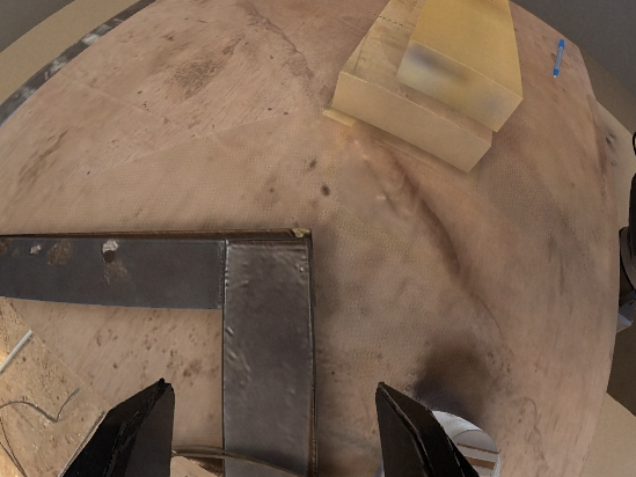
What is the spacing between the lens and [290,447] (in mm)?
112

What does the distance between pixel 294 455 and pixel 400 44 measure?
235mm

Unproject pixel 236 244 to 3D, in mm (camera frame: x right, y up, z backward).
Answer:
(-35, -3, -140)

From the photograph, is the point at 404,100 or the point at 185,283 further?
the point at 404,100

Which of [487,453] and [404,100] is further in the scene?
[404,100]

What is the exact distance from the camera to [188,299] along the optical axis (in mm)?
135

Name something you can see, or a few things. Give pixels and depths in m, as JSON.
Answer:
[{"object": "yellow wooden plank", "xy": [467, 49], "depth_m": 0.155}, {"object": "dark steel try square", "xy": [270, 432], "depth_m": 0.113}]

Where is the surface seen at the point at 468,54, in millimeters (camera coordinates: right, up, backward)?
(85, 98, -152)

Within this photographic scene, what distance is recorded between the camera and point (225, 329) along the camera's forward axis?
4.97 inches

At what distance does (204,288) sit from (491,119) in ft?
0.578

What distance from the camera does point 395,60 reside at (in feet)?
0.604

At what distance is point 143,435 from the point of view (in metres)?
0.059

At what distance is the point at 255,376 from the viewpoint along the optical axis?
121 mm

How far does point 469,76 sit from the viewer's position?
151mm

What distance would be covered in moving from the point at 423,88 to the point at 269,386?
16.9cm

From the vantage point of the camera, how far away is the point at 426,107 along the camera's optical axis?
17.1 cm

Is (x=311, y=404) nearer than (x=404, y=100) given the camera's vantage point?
Yes

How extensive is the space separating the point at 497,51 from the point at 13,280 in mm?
304
